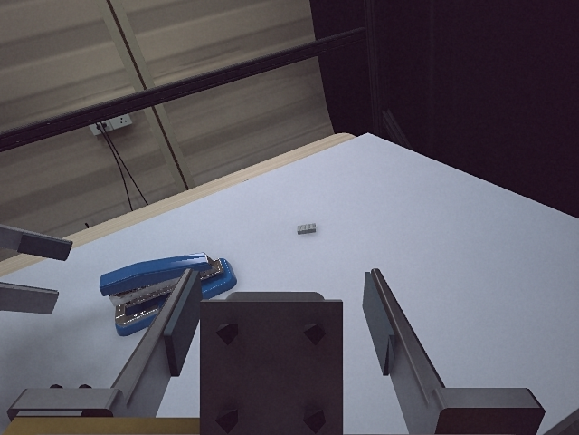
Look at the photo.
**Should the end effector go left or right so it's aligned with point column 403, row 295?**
right

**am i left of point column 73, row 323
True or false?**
false

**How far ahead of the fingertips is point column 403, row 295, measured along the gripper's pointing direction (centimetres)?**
13.5cm

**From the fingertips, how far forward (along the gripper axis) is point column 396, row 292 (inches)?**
5.5in

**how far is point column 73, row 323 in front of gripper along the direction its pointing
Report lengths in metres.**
0.177m

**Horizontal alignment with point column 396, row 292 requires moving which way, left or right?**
right

